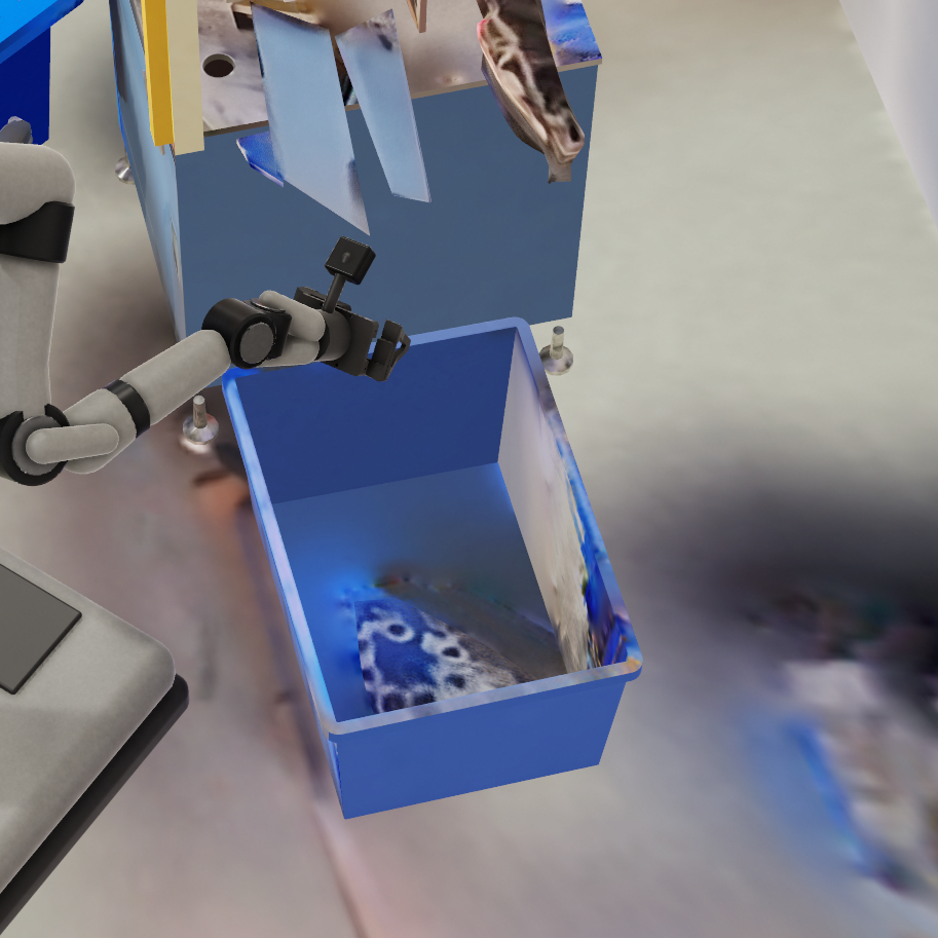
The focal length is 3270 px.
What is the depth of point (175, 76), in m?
4.010
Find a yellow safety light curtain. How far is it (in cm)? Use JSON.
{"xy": [177, 90], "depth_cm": 403.3}
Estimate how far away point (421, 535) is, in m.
4.571
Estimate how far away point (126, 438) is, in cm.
343.9
